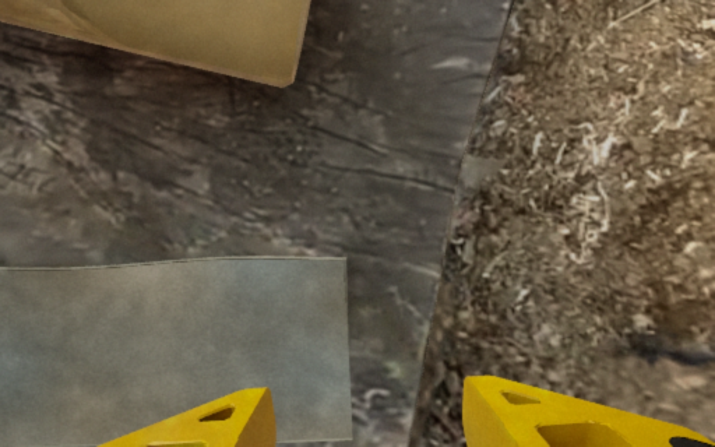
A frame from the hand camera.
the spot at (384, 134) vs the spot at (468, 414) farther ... The spot at (384, 134)
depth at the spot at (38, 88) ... 0.179 meters
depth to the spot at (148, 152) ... 0.177 meters
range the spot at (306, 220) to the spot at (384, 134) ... 0.044 meters
